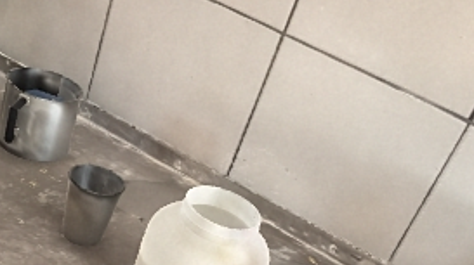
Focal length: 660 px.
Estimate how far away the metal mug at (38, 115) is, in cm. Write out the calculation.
Actual size: about 11.6 cm
Opposite edges: (1, 106), (74, 124)
Size in pixels = sqrt((74 - 1)^2 + (124 - 106)^2) = 75 px
Distance from the camera = focal length * actual size / size in pixels = 660 * 11.6 / 75 = 102.1 cm
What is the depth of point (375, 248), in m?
1.136
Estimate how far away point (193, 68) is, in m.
1.162
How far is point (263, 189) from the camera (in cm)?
118.8
